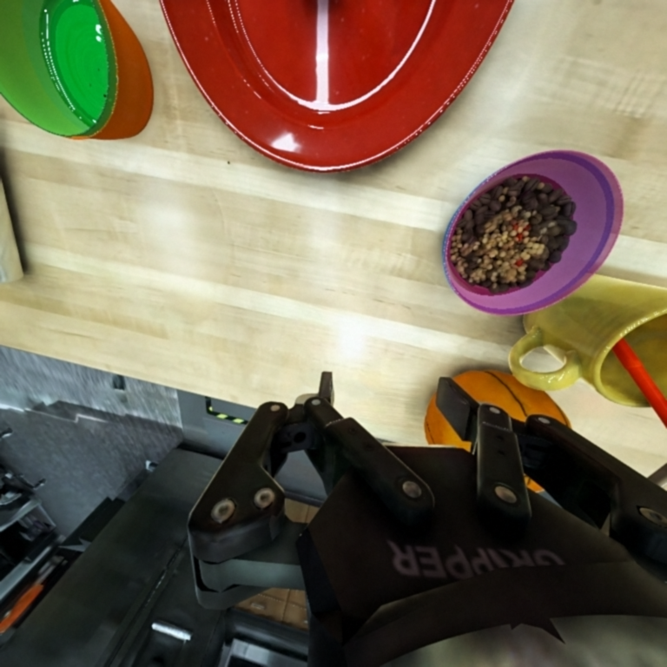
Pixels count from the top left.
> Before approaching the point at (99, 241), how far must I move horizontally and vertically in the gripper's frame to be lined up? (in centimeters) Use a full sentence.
The gripper should go 33.5 cm to the left and 11.0 cm up.
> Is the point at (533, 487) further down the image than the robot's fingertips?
Yes.
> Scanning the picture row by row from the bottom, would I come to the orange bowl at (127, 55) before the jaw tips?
No.
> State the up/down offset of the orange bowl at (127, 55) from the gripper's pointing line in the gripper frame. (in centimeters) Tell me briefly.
You need 24.0 cm up.
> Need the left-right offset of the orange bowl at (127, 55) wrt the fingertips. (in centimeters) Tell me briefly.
Estimate: 20.0 cm to the left.
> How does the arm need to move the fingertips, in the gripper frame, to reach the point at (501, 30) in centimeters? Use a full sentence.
Head 9.0 cm to the right, 24.9 cm up and 7.9 cm forward.
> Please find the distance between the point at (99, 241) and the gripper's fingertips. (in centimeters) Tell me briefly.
Something like 38.8 cm.
